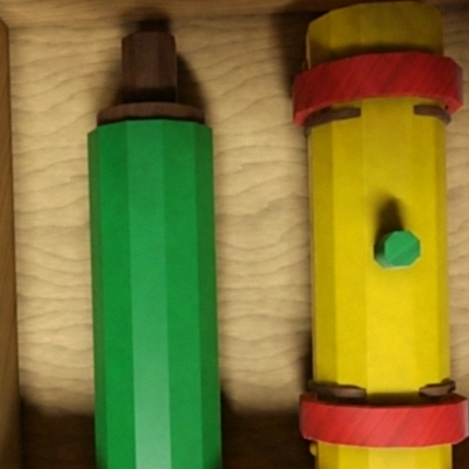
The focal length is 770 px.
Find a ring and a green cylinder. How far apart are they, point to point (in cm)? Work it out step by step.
Ring: pixel (444, 73), depth ≈ 22.9 cm
Green cylinder: pixel (140, 186), depth ≈ 24.1 cm
Offset across the image ≈ 9.6 cm
Depth offset = 24.1 - 22.9 = 1.2 cm
Distance = sqrt(offset across the image^2 + depth offset^2) = sqrt(9.6^2 + 1.2^2) = 9.7 cm
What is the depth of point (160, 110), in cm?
24.4
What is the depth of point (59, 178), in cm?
28.5
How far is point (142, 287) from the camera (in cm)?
24.2
